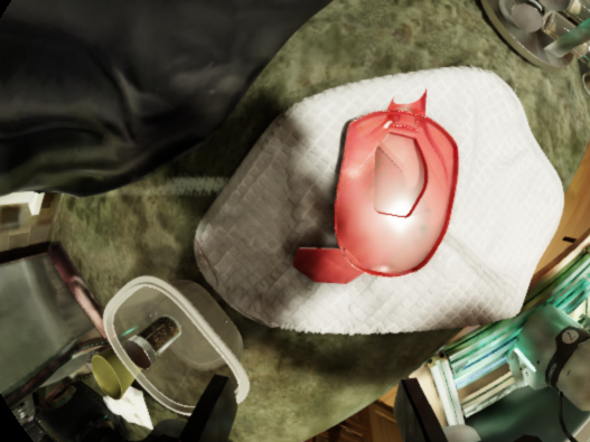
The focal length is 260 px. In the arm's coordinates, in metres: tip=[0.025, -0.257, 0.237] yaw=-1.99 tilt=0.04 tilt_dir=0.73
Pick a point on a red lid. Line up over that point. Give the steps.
Red lid: pixel (382, 177)
Where the gripper would land: (327, 264)
Offset right in the picture ≈ 0.057 m
Offset up in the picture ≈ 0.093 m
Picture right, in the arm's axes = (cos(yaw), sin(yaw)) = (cos(-1.99), sin(-1.99)) = (-0.407, -0.913)
Picture up, in the arm's axes = (-sin(yaw), cos(yaw)) = (0.913, -0.407)
Move = offset right × picture right + offset up × picture up = 0.057 × (-0.407, -0.913) + 0.093 × (0.913, -0.407) = (0.062, -0.090) m
New position = tip + move = (0.025, -0.257) + (0.062, -0.090) = (0.087, -0.347) m
Distance to move = √(0.062² + (-0.090)²) = 0.109 m
Lined up already (within 0.02 m)? 0.109 ≥ 0.02, so no
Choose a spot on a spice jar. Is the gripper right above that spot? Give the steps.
Spice jar: pixel (158, 331)
Where the gripper would land: (327, 264)
Offset right in the picture ≈ -0.218 m
Offset up in the picture ≈ -0.100 m
Picture right, in the arm's axes = (cos(yaw), sin(yaw)) = (cos(-1.99), sin(-1.99)) = (-0.407, -0.913)
Picture up, in the arm's axes = (-sin(yaw), cos(yaw)) = (0.913, -0.407)
Move = offset right × picture right + offset up × picture up = -0.218 × (-0.407, -0.913) + (-0.100) × (0.913, -0.407) = (-0.003, 0.240) m
New position = tip + move = (0.025, -0.257) + (-0.003, 0.240) = (0.022, -0.017) m
Distance to move = √((-0.003)² + 0.240²) = 0.240 m
Lined up (within 0.02 m)? 0.240 ≥ 0.02, so no
